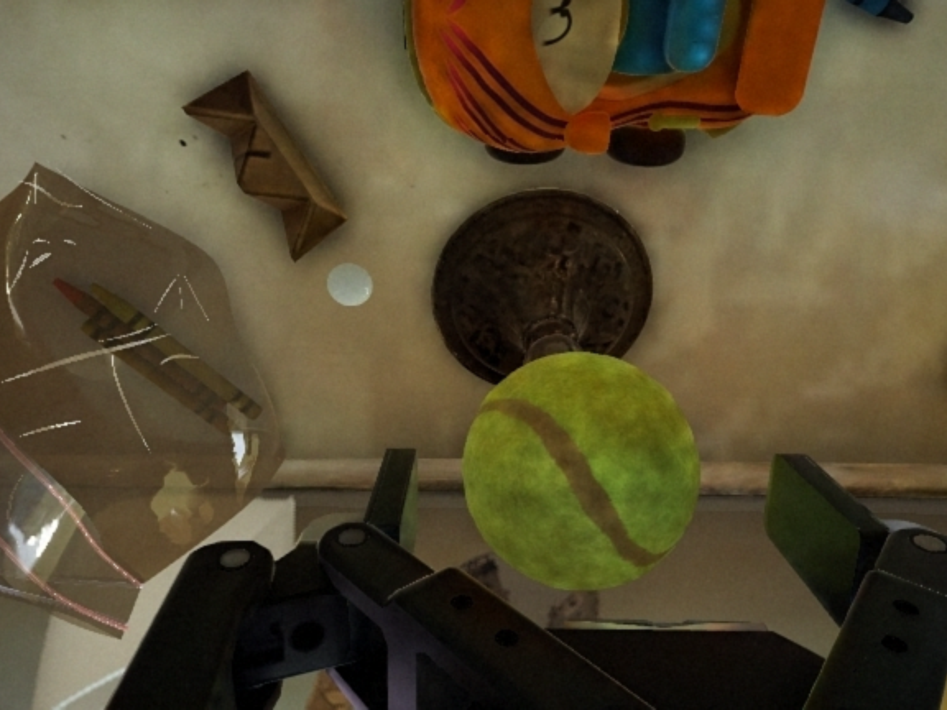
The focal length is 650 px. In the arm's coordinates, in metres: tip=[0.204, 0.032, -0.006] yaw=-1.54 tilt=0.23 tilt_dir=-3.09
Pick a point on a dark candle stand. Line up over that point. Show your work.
Dark candle stand: pixel (548, 278)
Spot straight below the gripper: (567, 382)
Gap right in the image ≈ 0.000 m
Gap up in the image ≈ 0.008 m
Image right, in the arm's axes = (cos(yaw), sin(yaw)) = (cos(-1.54), sin(-1.54)) = (0.031, -1.000)
Image up, in the arm's axes = (-sin(yaw), cos(yaw)) = (1.000, 0.031)
Move = gap right × image right + gap up × image up = 0.000 × (0.031, -1.000) + 0.008 × (1.000, 0.031) = (0.008, 0.000) m
Goal = tip + move = (0.204, 0.032) + (0.008, 0.000) = (0.212, 0.032) m
Length of the move = √(0.008² + 0.000²) = 0.008 m
Lined up before the move (within 0.02 m)? 0.008 < 0.02, so yes
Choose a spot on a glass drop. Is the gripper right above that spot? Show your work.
Glass drop: pixel (351, 280)
Spot straight below the gripper: (567, 382)
Gap right in the image ≈ -0.080 m
Gap up in the image ≈ 0.000 m
Image right, in the arm's axes = (cos(yaw), sin(yaw)) = (cos(-1.54), sin(-1.54)) = (0.031, -1.000)
Image up, in the arm's axes = (-sin(yaw), cos(yaw)) = (1.000, 0.031)
Move = gap right × image right + gap up × image up = -0.080 × (0.031, -1.000) + 0.000 × (1.000, 0.031) = (-0.002, 0.080) m
Goal = tip + move = (0.204, 0.032) + (-0.002, 0.080) = (0.202, 0.112) m
Length of the move = √((-0.002)² + 0.080²) = 0.080 m
Lined up (within 0.02 m)? 0.080 ≥ 0.02, so no
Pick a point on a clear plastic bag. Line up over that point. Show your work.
Clear plastic bag: pixel (60, 365)
Spot straight below the gripper: (567, 382)
Gap right in the image ≈ -0.158 m
Gap up in the image ≈ 0.003 m
Image right, in the arm's axes = (cos(yaw), sin(yaw)) = (cos(-1.54), sin(-1.54)) = (0.031, -1.000)
Image up, in the arm's axes = (-sin(yaw), cos(yaw)) = (1.000, 0.031)
Move = gap right × image right + gap up × image up = -0.158 × (0.031, -1.000) + 0.003 × (1.000, 0.031) = (-0.002, 0.158) m
Goal = tip + move = (0.204, 0.032) + (-0.002, 0.158) = (0.202, 0.190) m
Length of the move = √((-0.002)² + 0.158²) = 0.158 m
Lined up before the move (within 0.02 m)? 0.158 ≥ 0.02, so no
